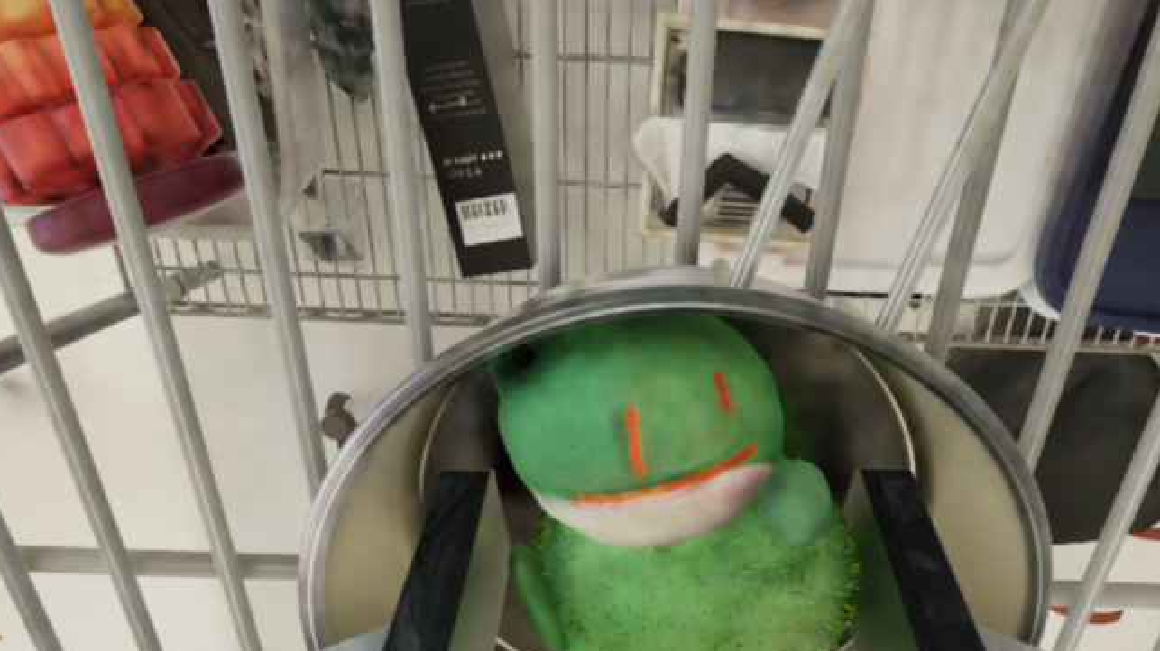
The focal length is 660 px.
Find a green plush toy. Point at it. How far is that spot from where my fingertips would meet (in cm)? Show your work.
Where the fingertips would meet: at (672, 495), depth ≈ 10.4 cm
Green plush toy: at (659, 511), depth ≈ 7.5 cm
Forward = object depth − fingertip depth = 7.5 − 10.4 = -2.9 cm
Right of the fingertips ≈ -0.3 cm
Down from the fingertips ≈ -0.2 cm
Distance = √(forward² + right² + down²) = √((-2.9)² + (-0.3)² + (-0.2)²) = 2.9 cm
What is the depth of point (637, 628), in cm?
8.3
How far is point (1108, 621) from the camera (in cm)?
95.5
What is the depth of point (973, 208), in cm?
9.3
